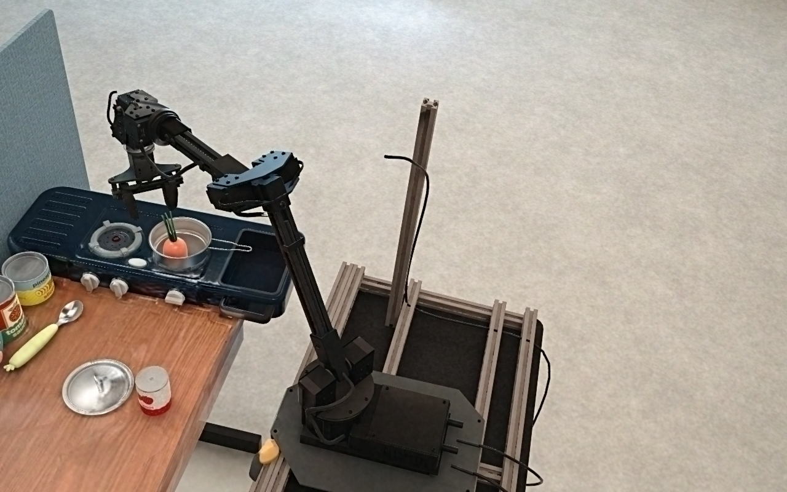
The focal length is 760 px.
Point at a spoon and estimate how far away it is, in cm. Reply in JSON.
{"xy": [35, 342], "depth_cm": 111.7}
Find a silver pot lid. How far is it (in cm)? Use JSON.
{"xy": [101, 397], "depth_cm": 107.6}
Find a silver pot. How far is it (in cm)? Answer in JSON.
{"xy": [183, 229], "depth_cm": 126.2}
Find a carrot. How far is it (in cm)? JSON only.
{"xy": [172, 245], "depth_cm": 119.0}
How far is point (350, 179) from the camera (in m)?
2.598
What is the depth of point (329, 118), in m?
2.845
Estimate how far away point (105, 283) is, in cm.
122.1
